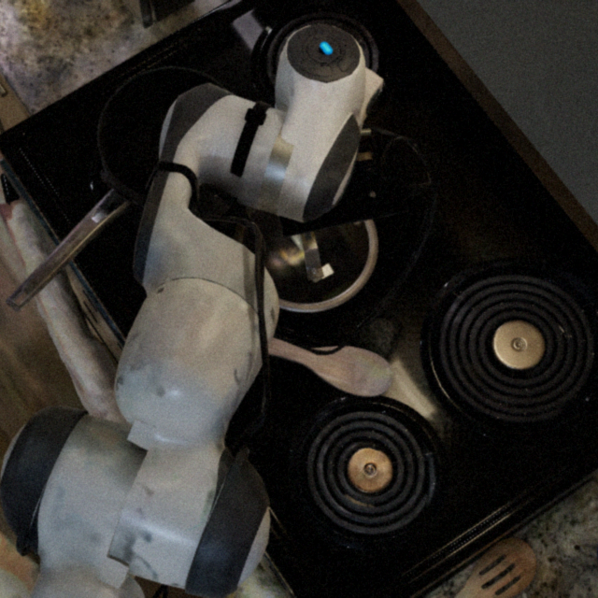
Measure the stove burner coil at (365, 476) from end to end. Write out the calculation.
Actual size ≈ 14.5 cm
Edges: (361, 411), (370, 534)
Apparent size = √((370 - 361)² + (534 - 411)²) = 123 px
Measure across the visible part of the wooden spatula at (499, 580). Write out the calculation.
Actual size ≈ 5.7 cm
Edges: (479, 559), (514, 595)
Apparent size = √((514 - 479)² + (595 - 559)²) = 50 px
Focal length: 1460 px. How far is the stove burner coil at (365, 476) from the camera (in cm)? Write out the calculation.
Distance from the camera = focal length · actual size / apparent size = 1460 · 14.5 / 123 = 172.1 cm
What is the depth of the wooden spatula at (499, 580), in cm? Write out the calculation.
Distance from the camera = focal length · actual size / apparent size = 1460 · 5.7 / 50 = 166.4 cm
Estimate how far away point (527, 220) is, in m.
1.82
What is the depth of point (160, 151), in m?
1.38
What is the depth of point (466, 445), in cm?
172.6
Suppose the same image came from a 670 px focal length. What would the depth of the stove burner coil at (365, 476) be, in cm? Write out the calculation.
Distance from the camera = focal length · actual size / apparent size = 670 · 14.5 / 123 = 79.0 cm
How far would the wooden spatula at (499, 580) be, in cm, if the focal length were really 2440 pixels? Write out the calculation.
Distance from the camera = focal length · actual size / apparent size = 2440 · 5.7 / 50 = 278.2 cm
